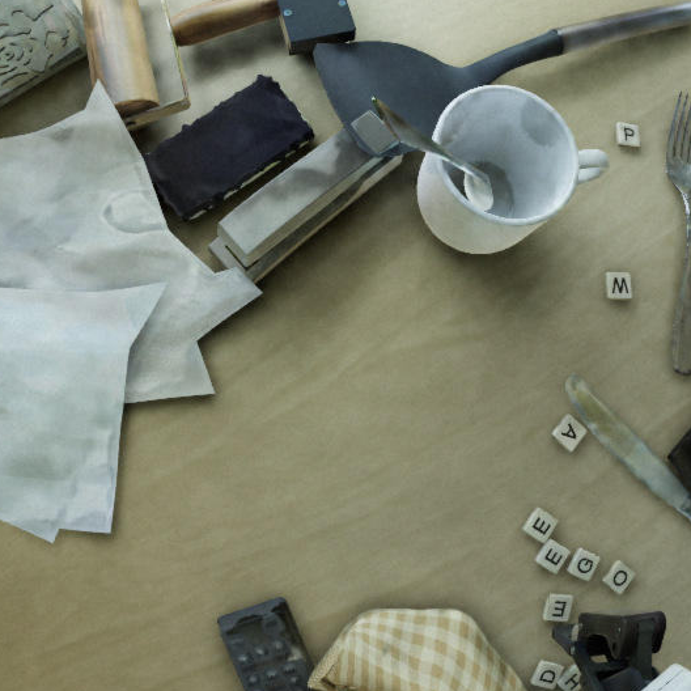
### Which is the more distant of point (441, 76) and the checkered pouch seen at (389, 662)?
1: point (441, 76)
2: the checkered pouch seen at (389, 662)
1

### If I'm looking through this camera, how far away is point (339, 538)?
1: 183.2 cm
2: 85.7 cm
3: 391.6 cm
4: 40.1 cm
4

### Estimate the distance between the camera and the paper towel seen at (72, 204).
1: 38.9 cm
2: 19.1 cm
1

